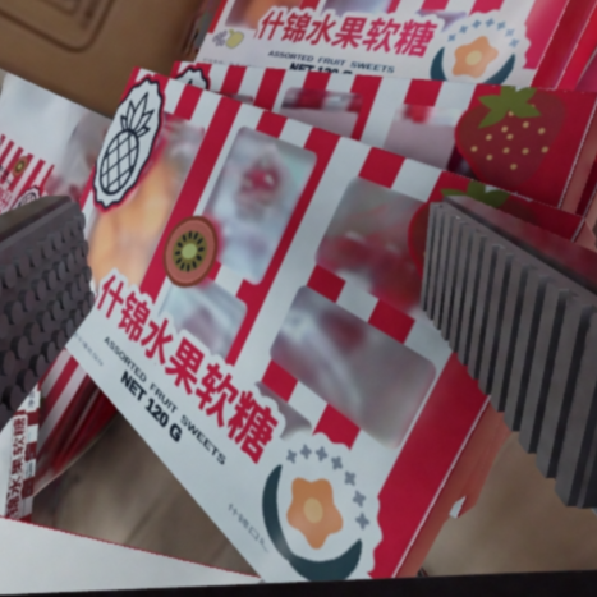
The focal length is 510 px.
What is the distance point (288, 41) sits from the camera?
26.2 centimetres

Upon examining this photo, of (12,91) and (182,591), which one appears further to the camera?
(12,91)

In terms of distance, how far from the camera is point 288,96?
0.21m

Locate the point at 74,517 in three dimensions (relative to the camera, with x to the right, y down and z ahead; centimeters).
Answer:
(-22.3, 21.6, 52.1)

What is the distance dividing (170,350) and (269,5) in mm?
207

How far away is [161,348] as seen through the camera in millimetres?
194

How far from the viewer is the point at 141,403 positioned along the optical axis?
0.20 meters

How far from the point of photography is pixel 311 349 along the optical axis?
15.5cm

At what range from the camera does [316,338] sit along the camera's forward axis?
15.4cm

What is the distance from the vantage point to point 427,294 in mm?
101

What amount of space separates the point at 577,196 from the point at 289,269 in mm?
95

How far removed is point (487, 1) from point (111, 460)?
0.49 m

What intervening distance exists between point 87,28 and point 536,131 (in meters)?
0.25

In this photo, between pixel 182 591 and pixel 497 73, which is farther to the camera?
pixel 497 73

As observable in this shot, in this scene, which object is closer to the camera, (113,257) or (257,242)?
(257,242)

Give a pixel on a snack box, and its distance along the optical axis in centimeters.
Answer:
(582, 44), 20.9 centimeters

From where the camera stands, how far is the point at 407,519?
0.13m

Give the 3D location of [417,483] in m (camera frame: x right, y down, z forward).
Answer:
(0.030, 0.046, 0.133)
